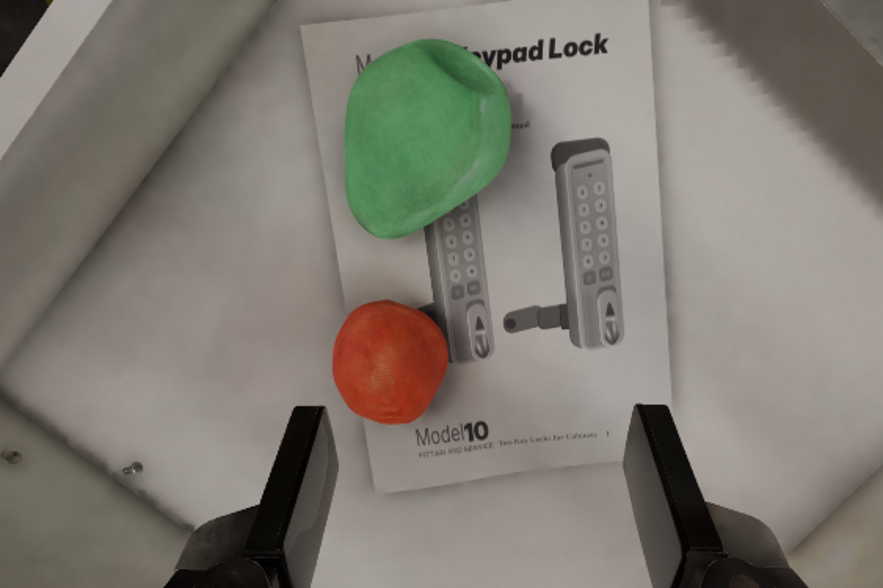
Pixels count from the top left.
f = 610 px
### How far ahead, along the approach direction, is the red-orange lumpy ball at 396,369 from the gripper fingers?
~3.3 inches

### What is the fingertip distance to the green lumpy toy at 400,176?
~4.4 inches

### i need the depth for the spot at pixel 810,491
~12.5 inches

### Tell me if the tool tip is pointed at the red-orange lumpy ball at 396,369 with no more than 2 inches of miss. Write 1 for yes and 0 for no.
0

